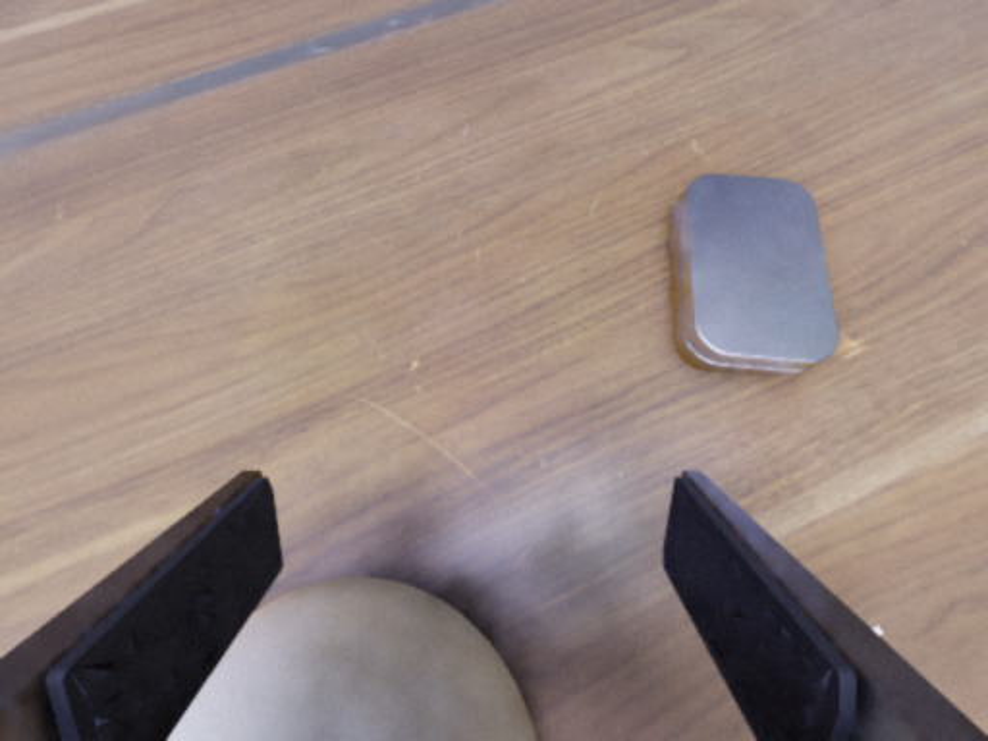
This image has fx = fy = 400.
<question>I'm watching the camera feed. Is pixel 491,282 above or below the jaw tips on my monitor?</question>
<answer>Above.</answer>
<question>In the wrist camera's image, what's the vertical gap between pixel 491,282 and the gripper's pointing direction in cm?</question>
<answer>4.5 cm up.</answer>
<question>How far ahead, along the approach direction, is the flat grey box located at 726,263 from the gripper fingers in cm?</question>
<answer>Approximately 10.7 cm.</answer>
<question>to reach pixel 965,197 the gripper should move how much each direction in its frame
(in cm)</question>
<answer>25.8 cm right; 8.8 cm up; 15.6 cm forward.</answer>
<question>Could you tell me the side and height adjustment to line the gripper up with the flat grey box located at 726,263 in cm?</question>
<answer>10.8 cm right; 5.4 cm up.</answer>
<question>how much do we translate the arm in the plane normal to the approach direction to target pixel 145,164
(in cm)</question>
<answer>19.2 cm left; 10.7 cm up.</answer>
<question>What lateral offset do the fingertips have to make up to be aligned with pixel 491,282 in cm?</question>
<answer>0.3 cm right.</answer>
